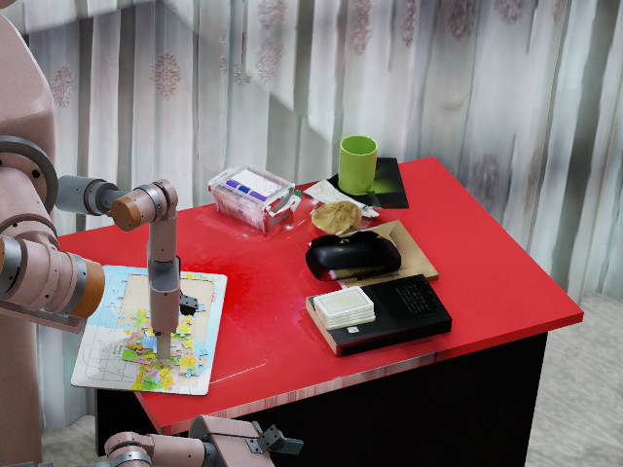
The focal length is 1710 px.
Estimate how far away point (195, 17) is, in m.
3.00
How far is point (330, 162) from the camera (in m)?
3.33
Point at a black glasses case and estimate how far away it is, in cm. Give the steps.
Position in the image: (349, 256)
Edge pixels: (307, 266), (398, 252)
Span in the image = sqrt((398 - 307)**2 + (266 - 252)**2) = 92 px
Physical span ~ 16.2 cm
Depth = focal length * physical span / span in the image = 1710 * 16.2 / 92 = 301.1 cm
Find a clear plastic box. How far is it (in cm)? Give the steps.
Position in the image: (259, 212)
Edge pixels: (238, 219), (262, 169)
Span in the image = sqrt((262 - 238)**2 + (219 - 169)**2) = 55 px
Physical span ~ 10.8 cm
Depth = focal length * physical span / span in the image = 1710 * 10.8 / 55 = 335.8 cm
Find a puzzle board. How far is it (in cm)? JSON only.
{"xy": [93, 366], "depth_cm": 279.1}
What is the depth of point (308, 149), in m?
3.29
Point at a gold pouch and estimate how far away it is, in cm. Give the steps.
Position in the image: (332, 213)
Edge pixels: (314, 225), (362, 210)
Span in the image = sqrt((362 - 314)**2 + (225 - 210)**2) = 50 px
Physical span ~ 9.7 cm
Depth = focal length * physical span / span in the image = 1710 * 9.7 / 50 = 331.7 cm
